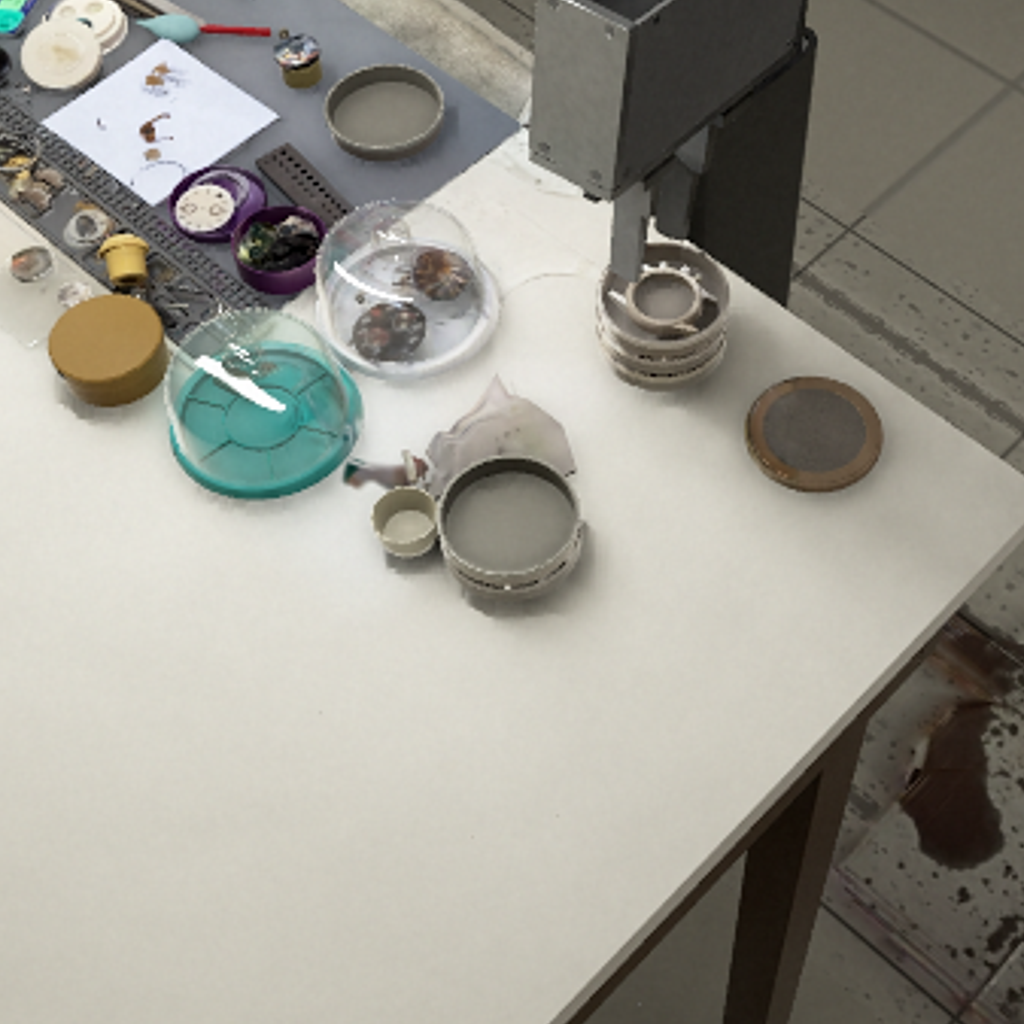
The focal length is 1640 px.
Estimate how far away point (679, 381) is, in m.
0.852
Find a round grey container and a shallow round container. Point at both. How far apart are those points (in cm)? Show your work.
Round grey container: at (527, 518), depth ≈ 79.9 cm
Shallow round container: at (390, 95), depth ≈ 97.0 cm
Gap in the image plane ≈ 26.6 cm
Depth gap = 97.0 − 79.9 = 17.1 cm
Distance = √(gap in the image plane² + depth gap²) = √(26.6² + 17.1²) = 31.6 cm
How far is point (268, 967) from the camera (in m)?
0.696
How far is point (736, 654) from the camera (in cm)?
77.8
